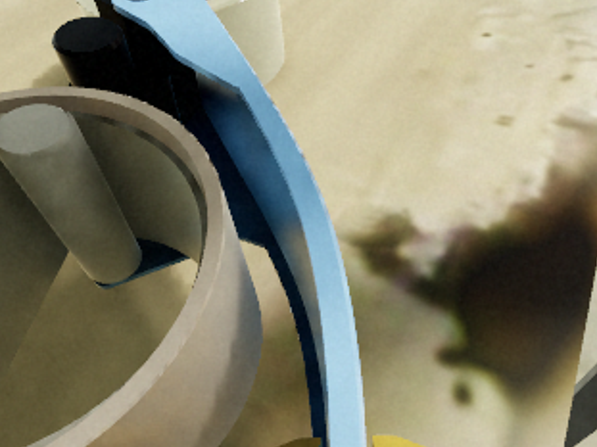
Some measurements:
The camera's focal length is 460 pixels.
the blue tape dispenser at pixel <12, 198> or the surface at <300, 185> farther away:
The blue tape dispenser at pixel <12, 198>
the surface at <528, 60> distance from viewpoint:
26.0 centimeters
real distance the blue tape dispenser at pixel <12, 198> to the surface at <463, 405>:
13.6 centimeters
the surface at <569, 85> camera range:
24.1 centimeters
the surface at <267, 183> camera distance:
13.1 centimeters
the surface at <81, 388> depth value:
15.5 centimeters
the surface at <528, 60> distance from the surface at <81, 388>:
27.3 centimeters
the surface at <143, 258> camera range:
14.3 centimeters
